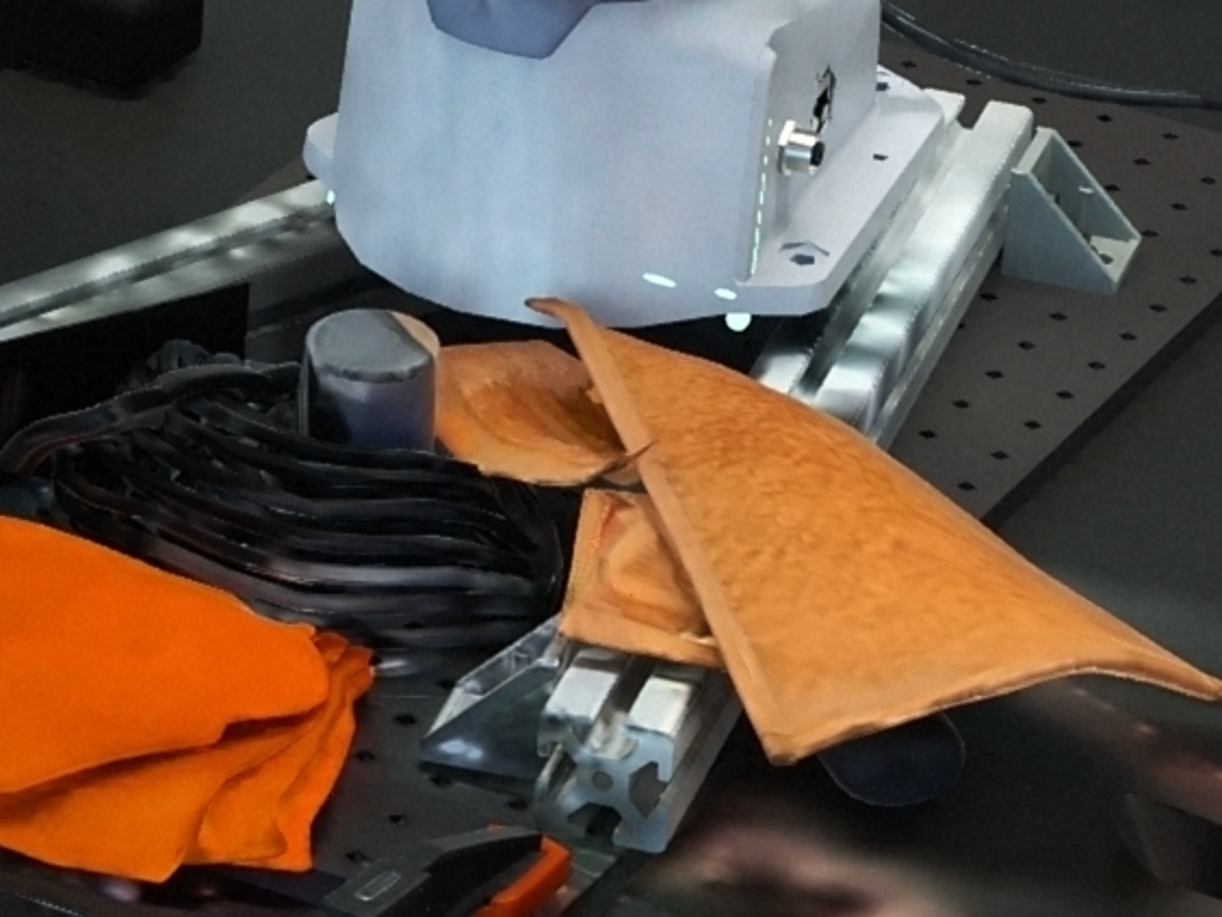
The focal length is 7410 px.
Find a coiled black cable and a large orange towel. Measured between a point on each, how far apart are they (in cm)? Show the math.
Coiled black cable: pixel (499, 575), depth: about 220.7 cm
Large orange towel: pixel (726, 547), depth: about 216.7 cm
Difference across the image: about 7.0 cm
Depth difference = 220.7 - 216.7 = 4.0 cm
Total distance = sqrt(difference across the image^2 + depth difference^2) = sqrt(7.0^2 + 4.0^2) = 8.1 cm
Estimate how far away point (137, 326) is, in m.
2.27
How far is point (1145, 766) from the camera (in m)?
2.21
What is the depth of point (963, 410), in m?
2.39
